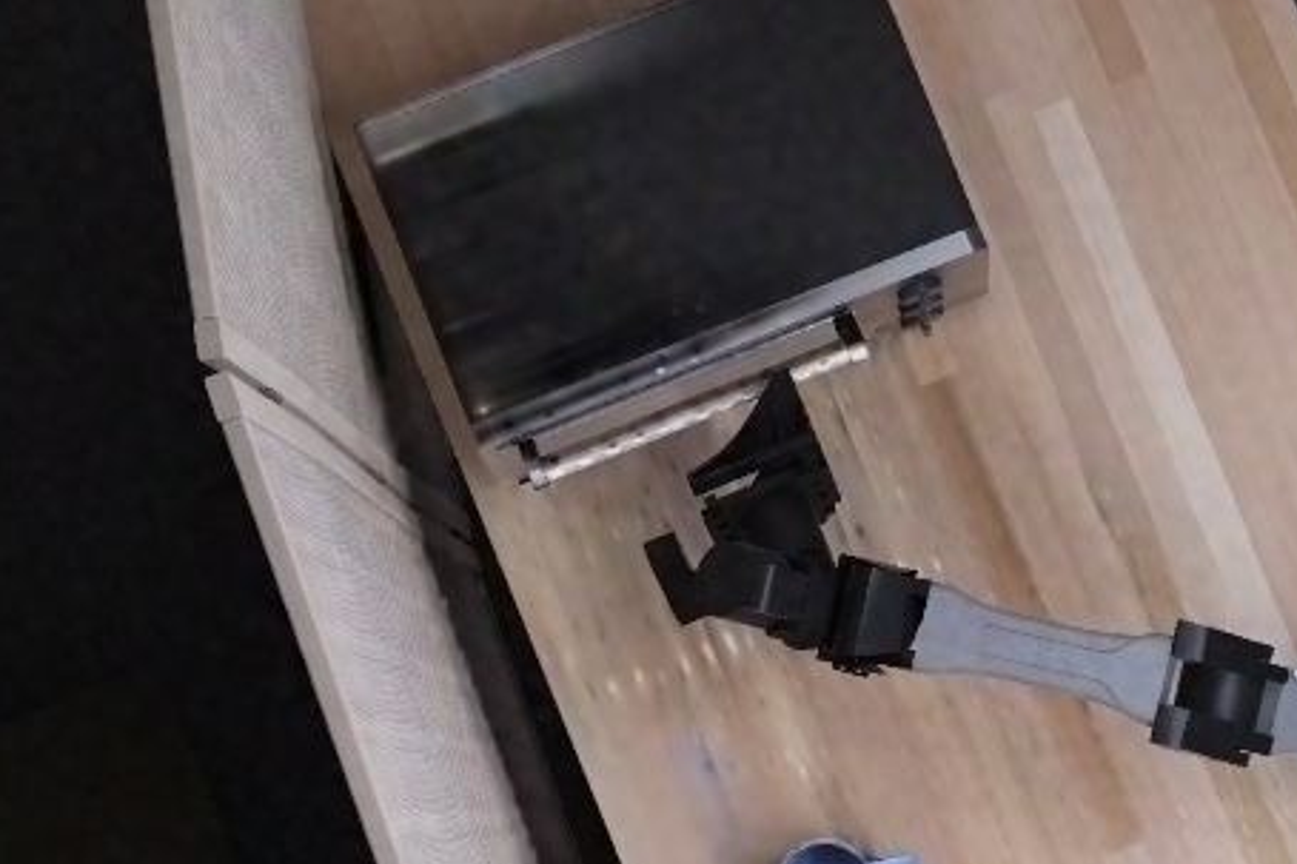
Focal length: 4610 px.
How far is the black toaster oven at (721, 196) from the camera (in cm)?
347.9
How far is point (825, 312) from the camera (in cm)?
348.5
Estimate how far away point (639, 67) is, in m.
3.489
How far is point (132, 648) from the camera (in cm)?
448.2
